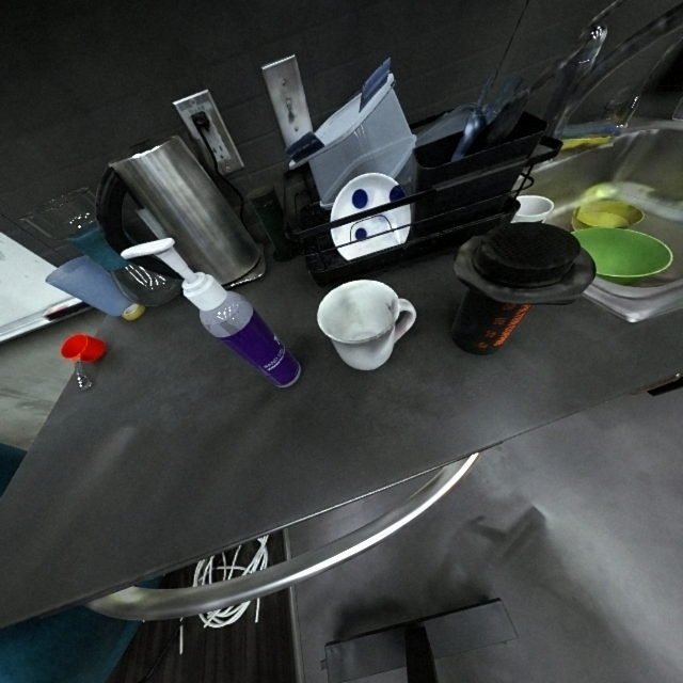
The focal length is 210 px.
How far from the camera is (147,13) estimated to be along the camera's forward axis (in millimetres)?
297

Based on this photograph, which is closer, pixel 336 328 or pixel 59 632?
pixel 336 328

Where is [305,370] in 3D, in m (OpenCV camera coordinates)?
(-0.054, 0.044, 0.310)

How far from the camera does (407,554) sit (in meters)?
0.778

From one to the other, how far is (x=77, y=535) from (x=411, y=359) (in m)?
0.469

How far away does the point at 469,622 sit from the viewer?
619 millimetres

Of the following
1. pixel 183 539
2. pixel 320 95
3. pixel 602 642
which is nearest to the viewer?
pixel 183 539

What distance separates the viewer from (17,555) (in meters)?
0.251

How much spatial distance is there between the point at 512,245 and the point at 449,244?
214mm

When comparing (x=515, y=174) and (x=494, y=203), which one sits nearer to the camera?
(x=515, y=174)

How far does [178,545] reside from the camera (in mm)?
221

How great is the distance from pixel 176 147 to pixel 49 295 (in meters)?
0.755

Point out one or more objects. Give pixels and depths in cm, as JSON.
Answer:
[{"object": "purple bottle", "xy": [251, 340], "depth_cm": 20.9}, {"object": "dark cylinder", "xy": [480, 317], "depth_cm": 21.8}, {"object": "utensil", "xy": [497, 79], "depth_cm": 18.8}, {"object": "silver kettle", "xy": [216, 247], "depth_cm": 40.0}, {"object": "black dish rack", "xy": [321, 249], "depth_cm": 46.8}, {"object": "red measuring scoop", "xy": [84, 350], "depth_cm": 40.8}]

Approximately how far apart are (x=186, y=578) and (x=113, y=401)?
1.080m

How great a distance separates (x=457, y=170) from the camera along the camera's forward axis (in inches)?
10.34

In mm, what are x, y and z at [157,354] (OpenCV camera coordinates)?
(-362, 26, 403)

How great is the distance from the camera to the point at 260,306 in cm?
41.7

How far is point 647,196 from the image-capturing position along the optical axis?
1.679 feet
